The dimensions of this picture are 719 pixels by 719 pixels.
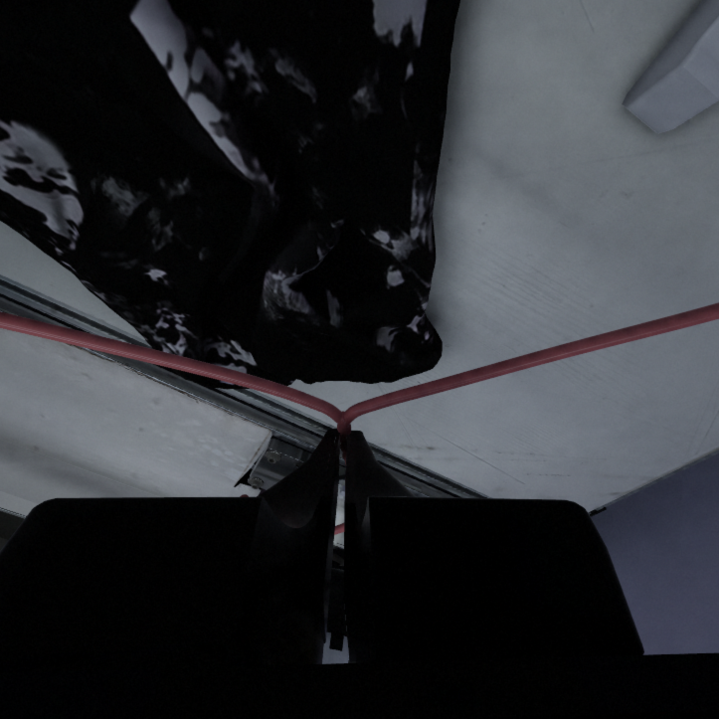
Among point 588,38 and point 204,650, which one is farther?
point 588,38

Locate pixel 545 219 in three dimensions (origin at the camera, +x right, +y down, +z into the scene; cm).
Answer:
(11.8, -8.9, 25.3)

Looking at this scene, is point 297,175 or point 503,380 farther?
point 503,380

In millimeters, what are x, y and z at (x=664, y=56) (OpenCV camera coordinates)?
(146, -145, 190)

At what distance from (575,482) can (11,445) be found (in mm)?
684

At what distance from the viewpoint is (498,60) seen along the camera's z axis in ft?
0.677

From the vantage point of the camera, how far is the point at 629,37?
0.635ft

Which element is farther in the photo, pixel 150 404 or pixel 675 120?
pixel 150 404

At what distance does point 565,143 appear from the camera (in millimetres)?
225

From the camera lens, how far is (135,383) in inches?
16.10

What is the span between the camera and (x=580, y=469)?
1.325ft

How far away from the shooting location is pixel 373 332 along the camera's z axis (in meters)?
0.283

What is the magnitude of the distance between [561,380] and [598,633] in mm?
339

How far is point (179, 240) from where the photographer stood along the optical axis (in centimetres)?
24.3

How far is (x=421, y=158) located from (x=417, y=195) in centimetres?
1.9

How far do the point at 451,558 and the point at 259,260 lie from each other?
0.248 m

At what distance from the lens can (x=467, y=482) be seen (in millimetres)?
444
